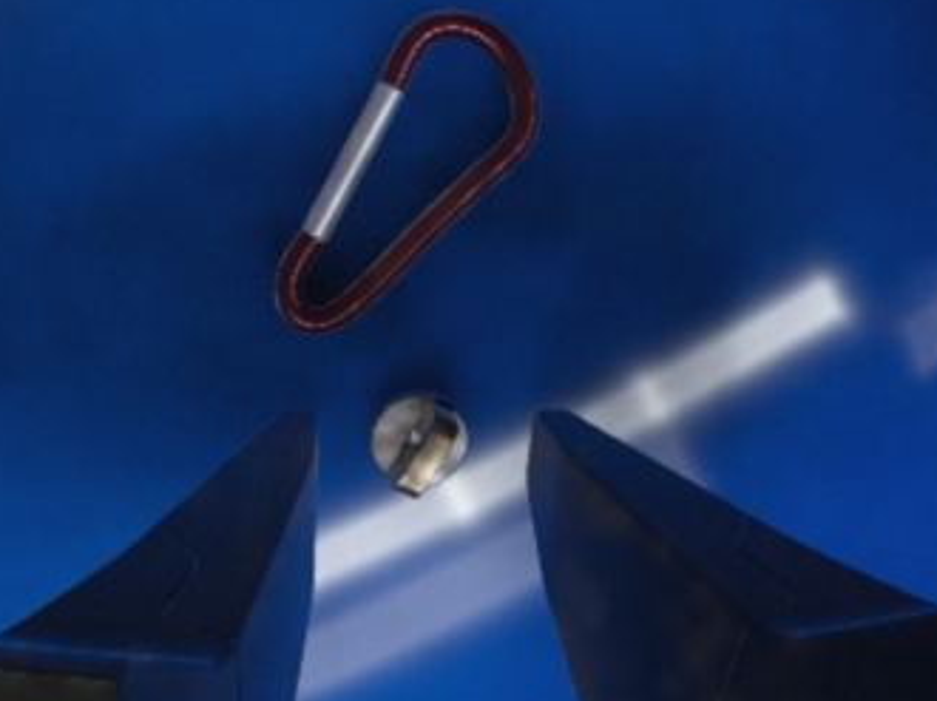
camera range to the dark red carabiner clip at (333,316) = 11 centimeters
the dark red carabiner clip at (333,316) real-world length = 4 centimeters
